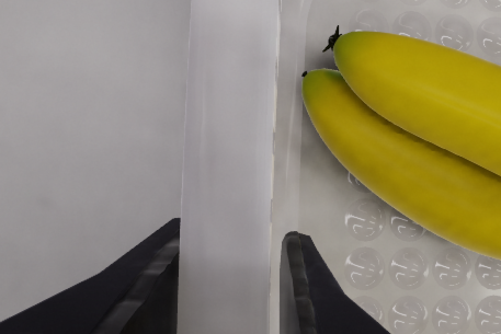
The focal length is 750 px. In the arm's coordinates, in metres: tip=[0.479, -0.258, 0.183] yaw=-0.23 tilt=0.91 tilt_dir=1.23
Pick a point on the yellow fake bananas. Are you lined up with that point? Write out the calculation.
Yellow fake bananas: pixel (453, 138)
Going straight down, the gripper lands at: (219, 199)
Error right in the picture ≈ 0.066 m
Error up in the picture ≈ 0.023 m
Picture right, in the arm's axes = (cos(yaw), sin(yaw)) = (cos(-0.23), sin(-0.23)) = (0.974, -0.228)
Picture up, in the arm's axes = (-sin(yaw), cos(yaw)) = (0.228, 0.974)
Move = error right * picture right + error up * picture up = 0.066 * (0.974, -0.228) + 0.023 * (0.228, 0.974) = (0.070, 0.007) m
Goal = tip + move = (0.479, -0.258) + (0.070, 0.007) = (0.549, -0.251) m
Length of the move = sqrt(0.070^2 + 0.007^2) = 0.070 m
Lined up (within 0.02 m)? 0.070 >= 0.02, so no
